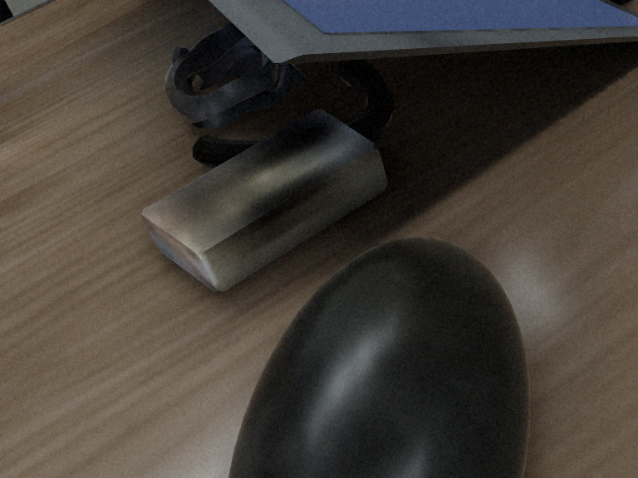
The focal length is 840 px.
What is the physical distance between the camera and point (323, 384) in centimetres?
18.2

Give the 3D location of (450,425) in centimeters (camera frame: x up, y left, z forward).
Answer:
(-3.9, -2.7, 17.3)

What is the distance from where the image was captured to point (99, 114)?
14.99 inches

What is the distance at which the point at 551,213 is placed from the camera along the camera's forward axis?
0.257 m

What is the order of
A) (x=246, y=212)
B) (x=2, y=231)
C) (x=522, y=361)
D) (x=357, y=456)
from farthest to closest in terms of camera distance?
(x=2, y=231) > (x=246, y=212) > (x=522, y=361) > (x=357, y=456)

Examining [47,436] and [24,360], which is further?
[24,360]

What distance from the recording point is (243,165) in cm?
28.7

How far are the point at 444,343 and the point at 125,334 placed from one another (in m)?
0.122

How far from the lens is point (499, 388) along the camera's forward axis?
18.5 centimetres

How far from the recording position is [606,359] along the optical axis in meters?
0.213

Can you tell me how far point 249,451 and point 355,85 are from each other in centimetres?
16.5

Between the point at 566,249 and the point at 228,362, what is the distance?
0.343ft

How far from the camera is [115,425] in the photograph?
241 millimetres

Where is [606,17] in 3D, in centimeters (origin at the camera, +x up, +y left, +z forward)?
(7.7, -10.0, 29.1)

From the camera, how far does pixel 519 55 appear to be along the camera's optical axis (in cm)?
32.5

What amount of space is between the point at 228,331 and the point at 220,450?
0.141ft

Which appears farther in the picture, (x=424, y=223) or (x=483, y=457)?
(x=424, y=223)
